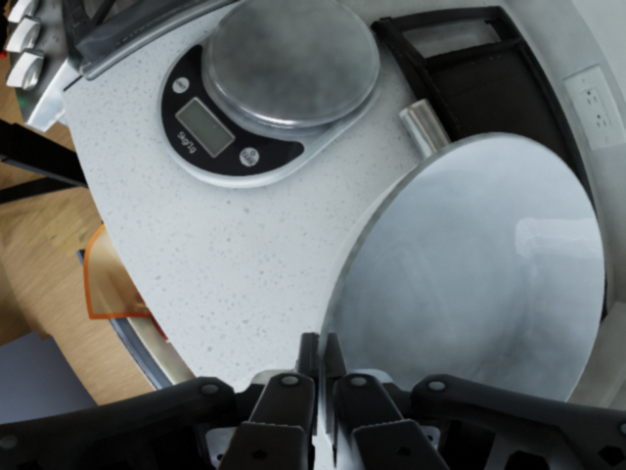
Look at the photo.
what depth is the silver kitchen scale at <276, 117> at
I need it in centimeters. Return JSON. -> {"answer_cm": 19.4}
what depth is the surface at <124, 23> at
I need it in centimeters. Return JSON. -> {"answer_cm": 17.4}
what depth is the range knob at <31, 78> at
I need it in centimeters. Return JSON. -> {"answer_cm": 16.5}
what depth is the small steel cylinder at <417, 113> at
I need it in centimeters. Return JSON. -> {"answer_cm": 22.5}
